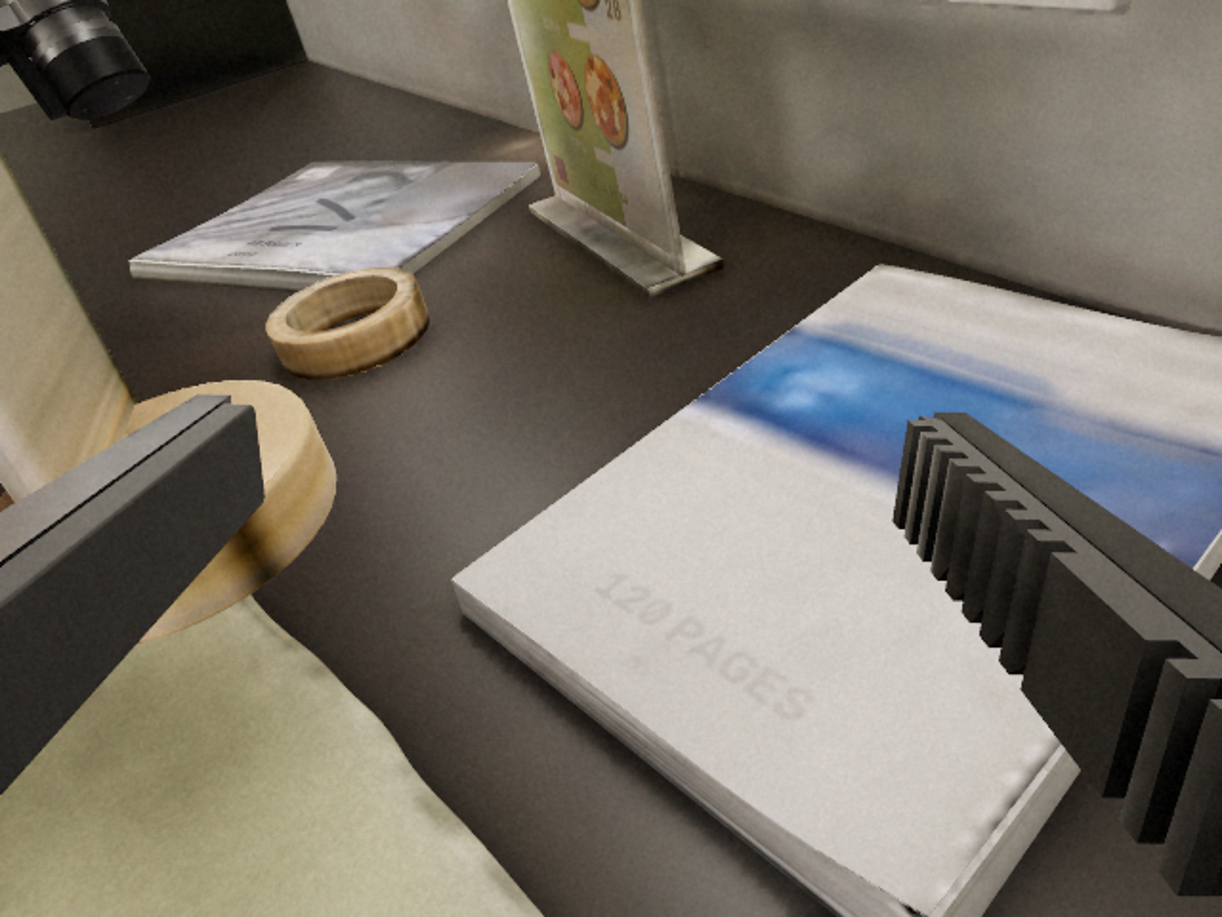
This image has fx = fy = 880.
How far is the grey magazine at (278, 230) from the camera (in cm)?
79.5
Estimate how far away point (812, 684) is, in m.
0.279
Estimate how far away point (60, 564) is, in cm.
6.0
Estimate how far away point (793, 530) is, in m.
0.337
